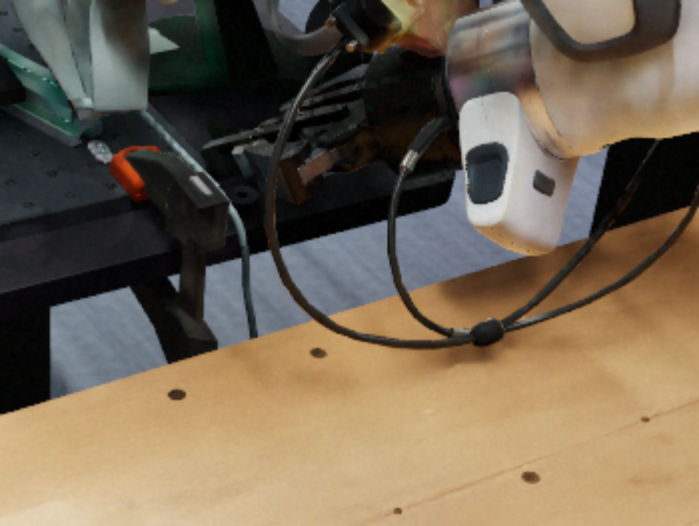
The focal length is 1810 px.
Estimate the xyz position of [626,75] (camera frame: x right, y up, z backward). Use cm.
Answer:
(13.4, 9.1, -88.5)

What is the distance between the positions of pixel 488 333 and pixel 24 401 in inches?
30.12

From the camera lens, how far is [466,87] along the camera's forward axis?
3.031 ft

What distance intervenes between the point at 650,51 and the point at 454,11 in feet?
0.39

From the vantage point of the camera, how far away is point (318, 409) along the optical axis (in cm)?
88.6

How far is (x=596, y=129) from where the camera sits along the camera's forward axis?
0.92 meters

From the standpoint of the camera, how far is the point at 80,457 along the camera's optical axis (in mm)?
841

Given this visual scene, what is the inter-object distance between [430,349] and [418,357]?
0.071 ft

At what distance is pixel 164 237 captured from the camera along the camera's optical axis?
102.6 cm

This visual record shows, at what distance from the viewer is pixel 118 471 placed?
83.5 centimetres

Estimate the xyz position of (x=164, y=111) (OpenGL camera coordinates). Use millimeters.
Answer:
(-117, 96, -1144)

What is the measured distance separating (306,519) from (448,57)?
0.26 metres

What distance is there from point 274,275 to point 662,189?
102.7 cm

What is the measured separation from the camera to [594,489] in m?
0.85

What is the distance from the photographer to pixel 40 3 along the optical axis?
40.76 inches

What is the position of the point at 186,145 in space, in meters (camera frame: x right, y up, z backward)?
(-0.098, 0.071, -1.088)

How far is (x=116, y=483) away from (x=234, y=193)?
0.910 ft

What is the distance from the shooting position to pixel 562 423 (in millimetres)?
894
